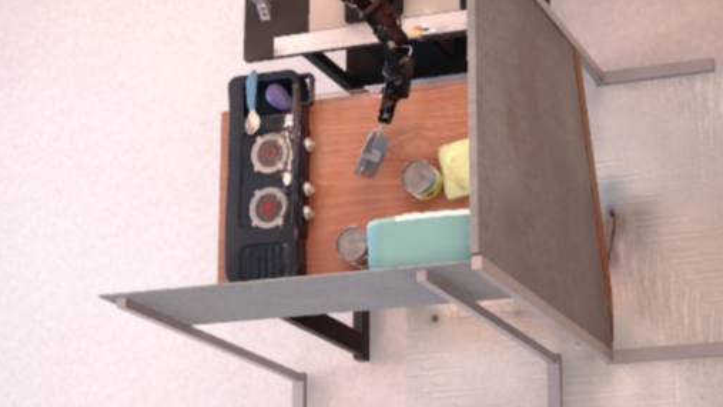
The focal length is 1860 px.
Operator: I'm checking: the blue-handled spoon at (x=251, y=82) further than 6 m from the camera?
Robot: No
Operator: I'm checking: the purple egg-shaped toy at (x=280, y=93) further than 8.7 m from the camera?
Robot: No
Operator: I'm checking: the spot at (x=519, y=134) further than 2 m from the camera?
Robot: Yes
